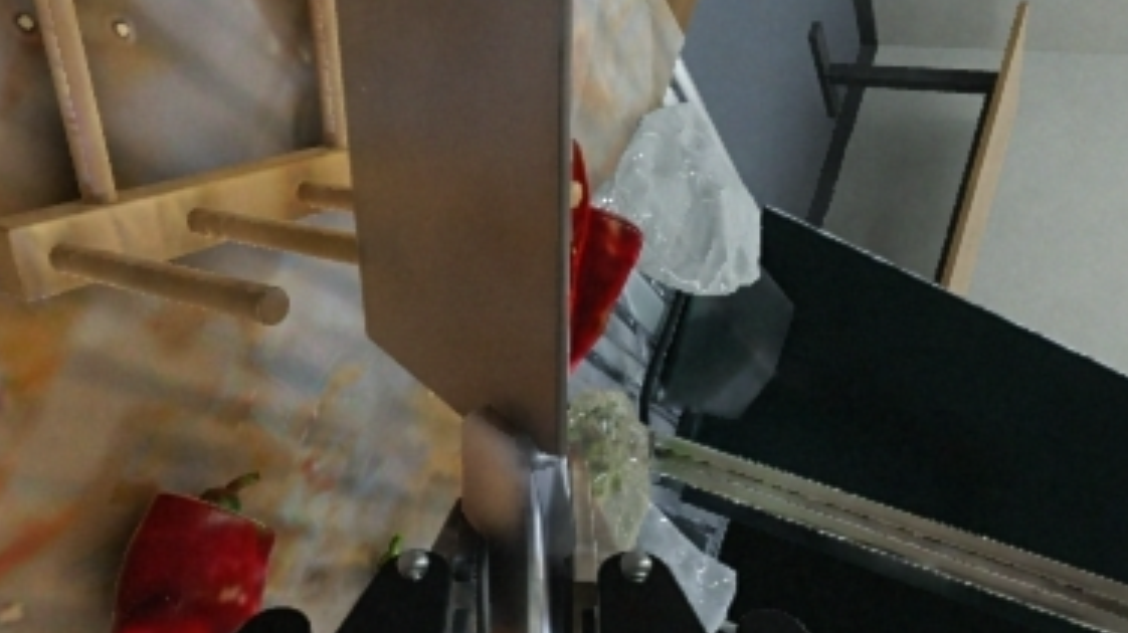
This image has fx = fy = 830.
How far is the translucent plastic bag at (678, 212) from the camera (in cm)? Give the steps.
Physical span ≈ 12.6 cm
Opposite edges: (633, 135), (726, 293)
Span in pixels = √((726 - 633)² + (293 - 135)²) = 183 px
Distance = focal length × physical span / span in pixels = 830 × 12.6 / 183 = 57.1 cm
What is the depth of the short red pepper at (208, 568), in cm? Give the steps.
Physical span ≈ 4.8 cm
Opposite edges: (124, 551), (268, 581)
Span in pixels = √((268 - 124)² + (581 - 551)²) = 147 px
Distance = focal length × physical span / span in pixels = 830 × 4.8 / 147 = 27.1 cm
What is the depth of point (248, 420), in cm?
32.5
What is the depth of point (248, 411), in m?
0.324
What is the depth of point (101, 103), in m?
0.250
